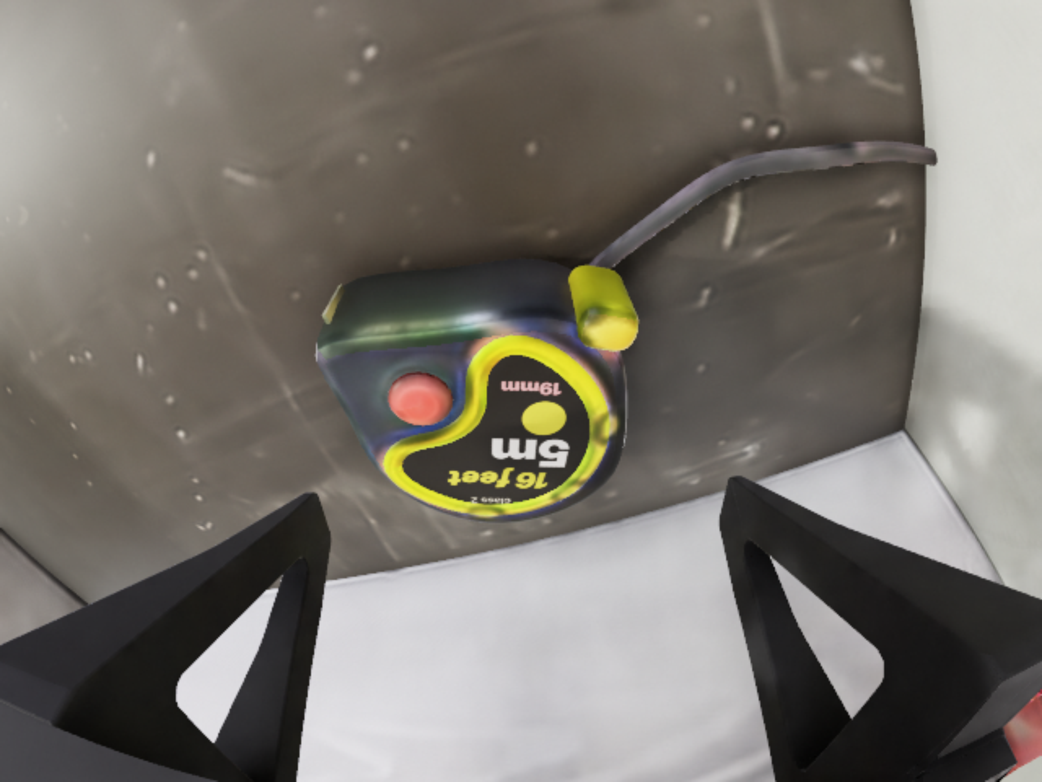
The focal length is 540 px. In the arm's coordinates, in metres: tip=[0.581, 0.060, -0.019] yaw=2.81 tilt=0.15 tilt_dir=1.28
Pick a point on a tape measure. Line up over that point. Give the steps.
Tape measure: pixel (453, 404)
Spot straight below the gripper: (520, 438)
Gap right in the picture ≈ -0.015 m
Gap up in the picture ≈ 0.011 m
Picture right, in the arm's axes = (cos(yaw), sin(yaw)) = (cos(2.81), sin(2.81)) = (-0.946, 0.326)
Picture up, in the arm's axes = (-sin(yaw), cos(yaw)) = (-0.326, -0.946)
Move = gap right · picture right + gap up · picture up = -0.015 · (-0.946, 0.326) + 0.011 · (-0.326, -0.946) = (0.011, -0.015) m
Goal = tip + move = (0.581, 0.060) + (0.011, -0.015) = (0.592, 0.045) m
Length of the move = √(0.011² + (-0.015)²) = 0.019 m
Lined up before moving (within 0.02 m)? 0.019 < 0.02, so yes
